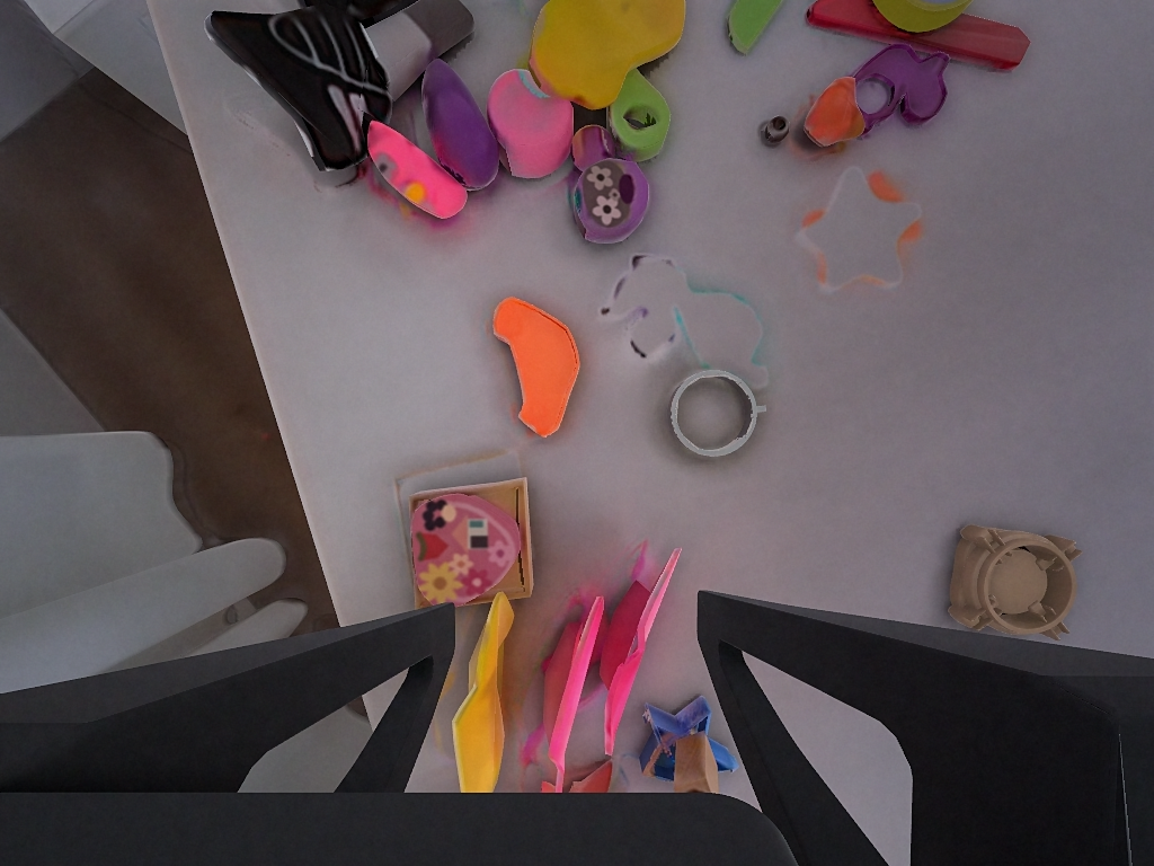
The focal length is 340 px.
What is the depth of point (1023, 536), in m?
0.165
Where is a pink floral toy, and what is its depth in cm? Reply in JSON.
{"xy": [478, 520], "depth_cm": 15.6}
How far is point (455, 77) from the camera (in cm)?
14.6
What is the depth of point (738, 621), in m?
0.073
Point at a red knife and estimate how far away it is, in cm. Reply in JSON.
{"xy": [987, 46], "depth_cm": 16.6}
